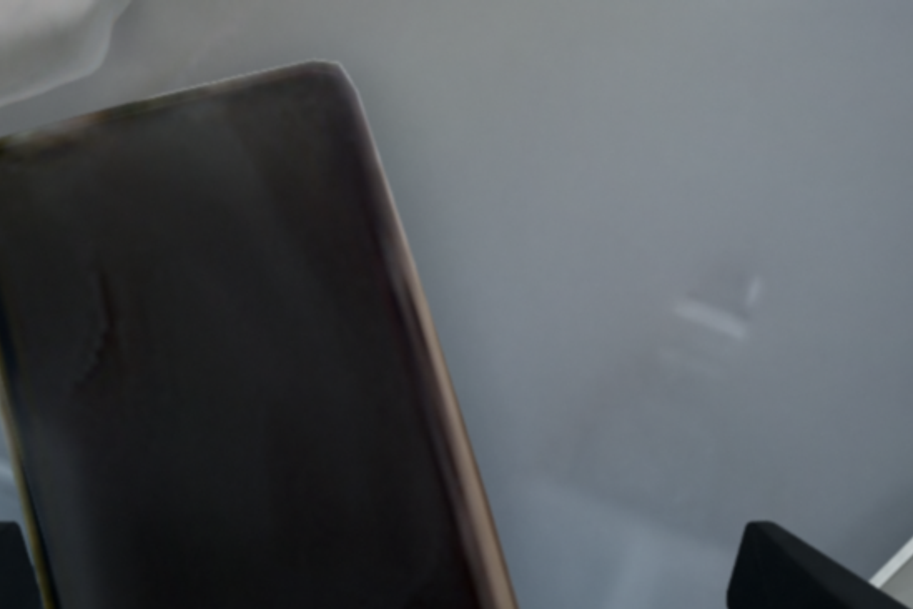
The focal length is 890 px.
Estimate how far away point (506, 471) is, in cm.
15.6
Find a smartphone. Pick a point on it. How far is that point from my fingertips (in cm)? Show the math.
Where the fingertips would meet: pixel (381, 558), depth ≈ 11.2 cm
Smartphone: pixel (157, 396), depth ≈ 14.2 cm
Forward = object depth - fingertip depth = 14.2 - 11.2 = 3.0 cm
Right of the fingertips ≈ -3.6 cm
Down from the fingertips ≈ -1.9 cm
Distance = √(forward² + right² + down²) = √(3.0² + (-3.6)² + (-1.9)²) = 5.1 cm
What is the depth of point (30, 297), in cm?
14.2
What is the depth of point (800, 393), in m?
0.155
